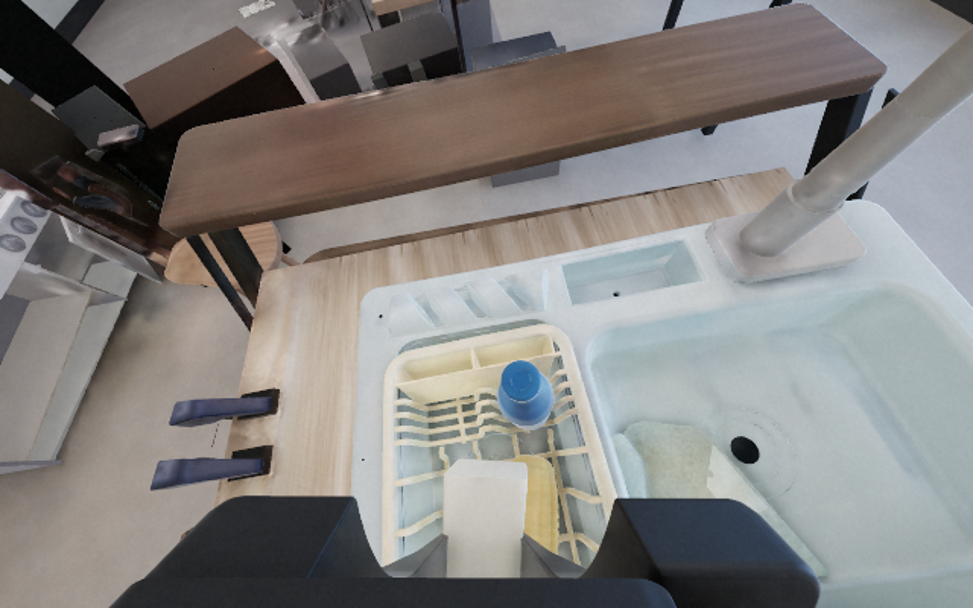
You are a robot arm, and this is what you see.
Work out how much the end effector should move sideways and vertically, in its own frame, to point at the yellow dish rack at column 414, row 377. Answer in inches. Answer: Left by 2.1 inches, up by 0.8 inches.
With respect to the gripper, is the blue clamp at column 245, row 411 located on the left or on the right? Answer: Left.
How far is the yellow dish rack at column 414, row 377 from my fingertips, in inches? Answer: 4.9 inches.
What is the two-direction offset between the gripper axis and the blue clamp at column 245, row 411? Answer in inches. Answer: Left by 8.4 inches, down by 1.1 inches.
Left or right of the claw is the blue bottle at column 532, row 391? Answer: Right.
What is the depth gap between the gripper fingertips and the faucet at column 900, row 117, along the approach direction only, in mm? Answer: 40 millimeters.
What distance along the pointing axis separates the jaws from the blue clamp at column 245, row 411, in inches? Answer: 5.5 inches.
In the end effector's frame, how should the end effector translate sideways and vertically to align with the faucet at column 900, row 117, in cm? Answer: Right by 17.8 centimeters, up by 17.7 centimeters.
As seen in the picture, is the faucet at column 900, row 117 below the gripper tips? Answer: No.
